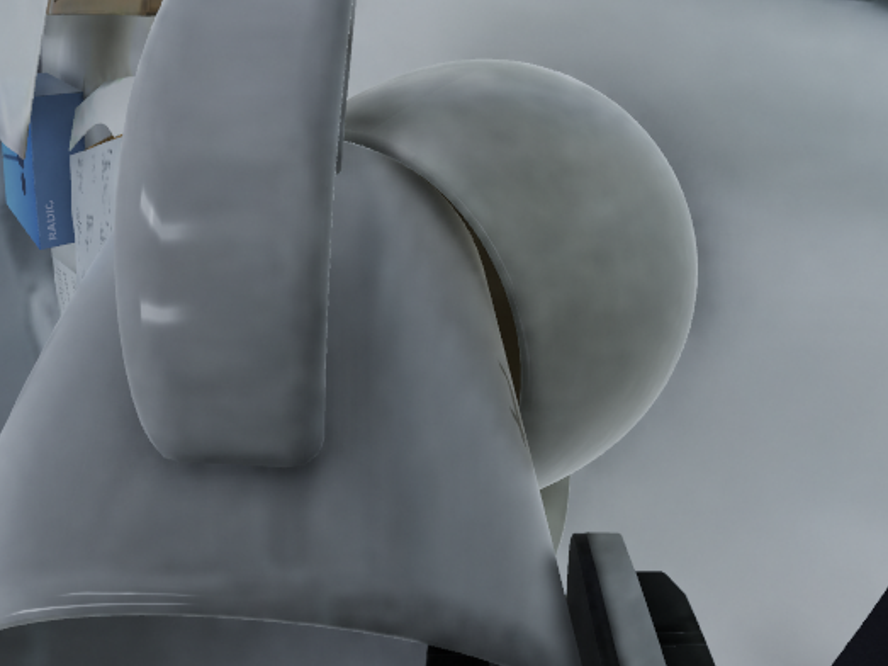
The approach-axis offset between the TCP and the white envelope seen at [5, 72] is 28.3 cm.
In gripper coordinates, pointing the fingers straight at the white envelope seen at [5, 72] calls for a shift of 31.2 cm to the left and 13.6 cm up.
